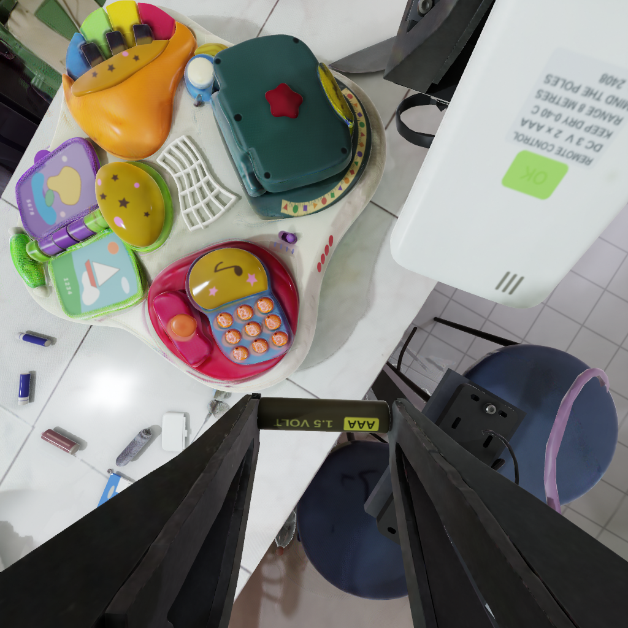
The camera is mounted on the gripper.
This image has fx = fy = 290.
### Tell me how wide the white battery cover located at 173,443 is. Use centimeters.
I'd say 3.4 cm.

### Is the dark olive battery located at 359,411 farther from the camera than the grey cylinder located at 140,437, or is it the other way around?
Looks like the grey cylinder.

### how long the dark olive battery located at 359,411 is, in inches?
1.7 in or so.

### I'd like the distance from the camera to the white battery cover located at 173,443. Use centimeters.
38.9 cm.

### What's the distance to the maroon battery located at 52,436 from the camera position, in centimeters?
It's roughly 39.1 cm from the lens.

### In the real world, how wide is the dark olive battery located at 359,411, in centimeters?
Roughly 1.0 cm.

